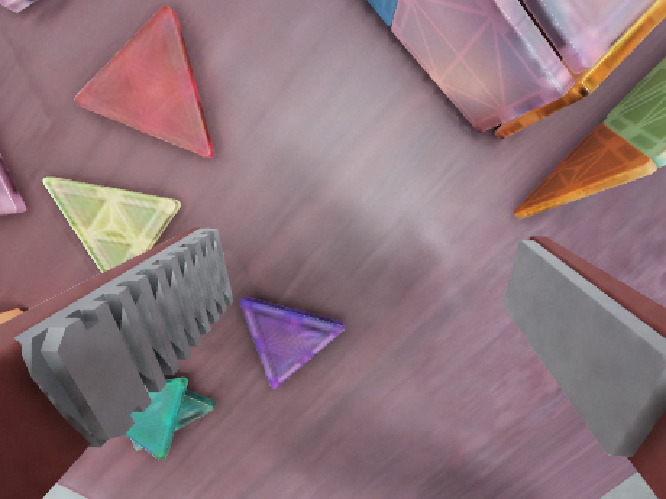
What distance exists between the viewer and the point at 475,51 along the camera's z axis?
0.124m

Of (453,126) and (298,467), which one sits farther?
(298,467)

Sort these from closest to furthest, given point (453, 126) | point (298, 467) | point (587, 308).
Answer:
point (587, 308)
point (453, 126)
point (298, 467)

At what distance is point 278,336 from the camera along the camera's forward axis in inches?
8.00

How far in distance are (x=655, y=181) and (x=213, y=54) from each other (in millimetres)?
278

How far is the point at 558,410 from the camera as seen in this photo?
20.7 cm

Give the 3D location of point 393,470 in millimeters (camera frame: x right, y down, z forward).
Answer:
(53, 189, 228)

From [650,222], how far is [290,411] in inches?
11.39

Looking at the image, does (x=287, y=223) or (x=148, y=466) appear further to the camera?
(x=148, y=466)

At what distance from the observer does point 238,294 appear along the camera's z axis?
0.206 metres

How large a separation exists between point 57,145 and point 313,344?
0.188 metres

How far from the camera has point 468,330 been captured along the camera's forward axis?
0.655ft

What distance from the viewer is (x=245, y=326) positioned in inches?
8.29

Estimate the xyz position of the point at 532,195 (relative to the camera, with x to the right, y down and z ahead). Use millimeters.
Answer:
(127, -32, 175)

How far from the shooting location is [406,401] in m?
0.214

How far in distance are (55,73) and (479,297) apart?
10.98 inches

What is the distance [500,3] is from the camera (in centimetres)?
9.9
